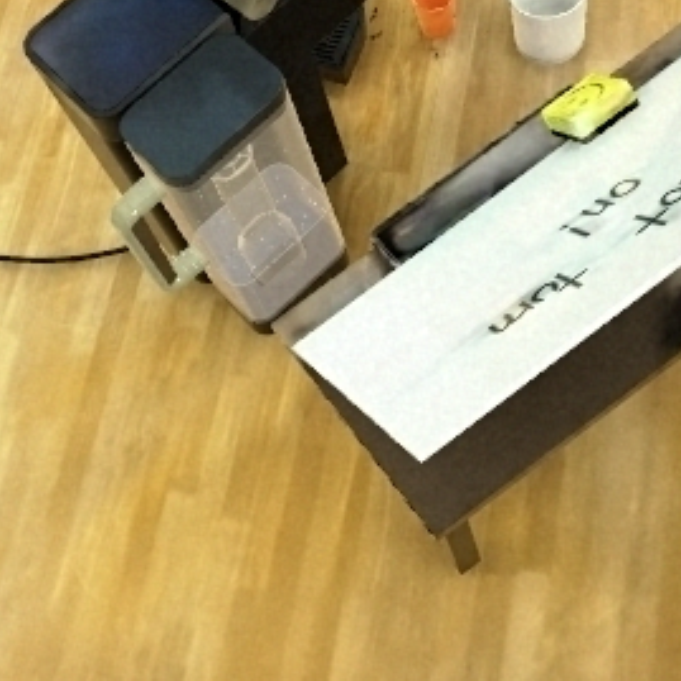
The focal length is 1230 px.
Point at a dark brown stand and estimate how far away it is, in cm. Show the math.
Pixel: (479, 183)
Endpoints: (380, 252), (548, 127)
Span in the image = sqrt((548 - 380)**2 + (252 - 127)**2) = 209 px
Real span ~ 16.0 cm
Distance from the camera = focal length * real span / span in the image = 1230 * 16.0 / 209 = 94.2 cm
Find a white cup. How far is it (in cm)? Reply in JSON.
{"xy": [543, 24], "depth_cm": 112.1}
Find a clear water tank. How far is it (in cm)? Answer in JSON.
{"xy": [287, 229], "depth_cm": 101.6}
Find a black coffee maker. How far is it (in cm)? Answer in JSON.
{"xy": [105, 59], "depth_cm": 93.8}
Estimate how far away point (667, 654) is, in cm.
92.9
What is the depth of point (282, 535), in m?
1.048
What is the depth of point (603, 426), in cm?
101.7
